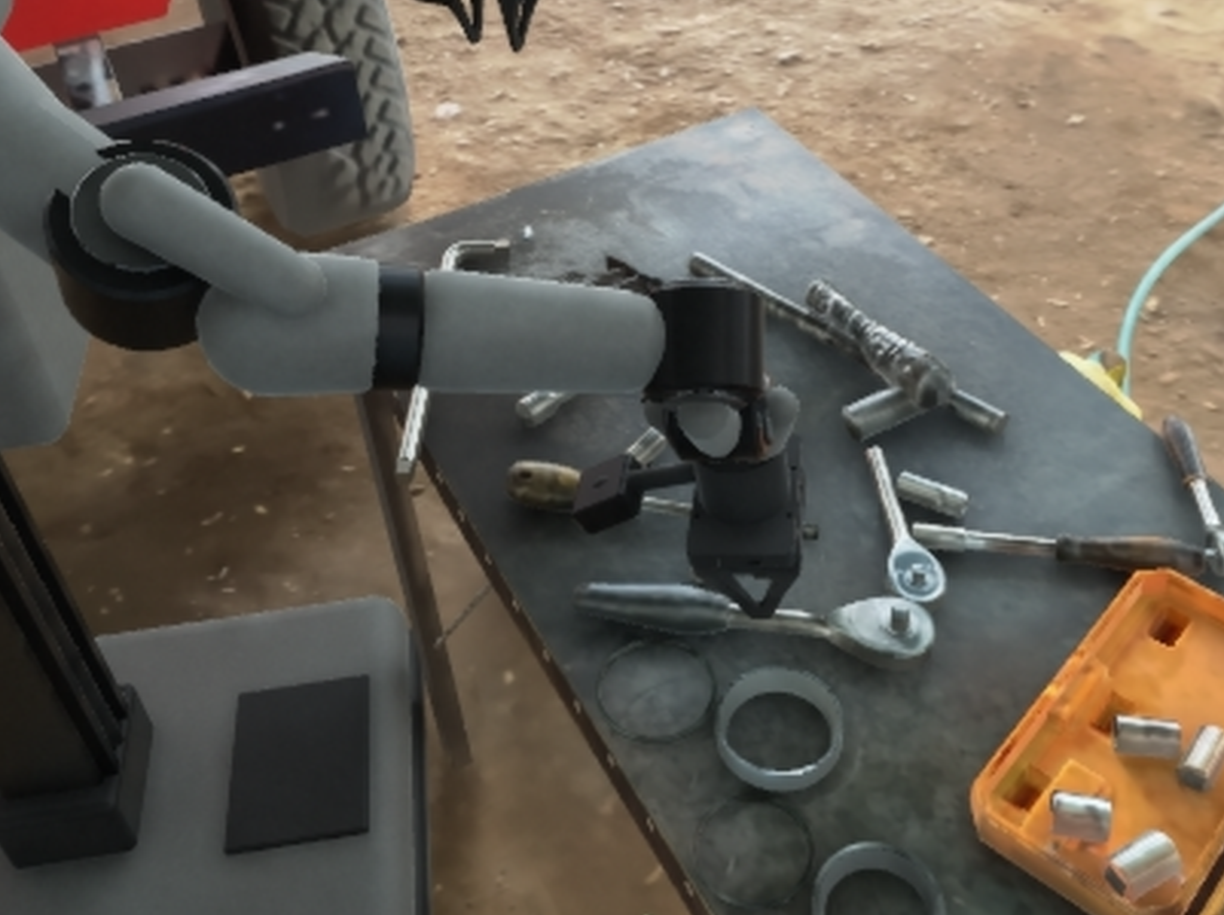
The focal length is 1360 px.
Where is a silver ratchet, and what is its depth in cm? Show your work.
Pixel: (865, 629)
Edges: (605, 617), (936, 636)
Size in pixels = √((936 - 605)² + (636 - 617)²) = 332 px
Physical size ≈ 22.5 cm
Depth = focal length × physical size / size in pixels = 1360 × 22.5 / 332 = 92.2 cm
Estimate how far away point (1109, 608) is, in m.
0.909
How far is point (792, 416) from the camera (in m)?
0.752
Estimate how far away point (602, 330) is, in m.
0.679
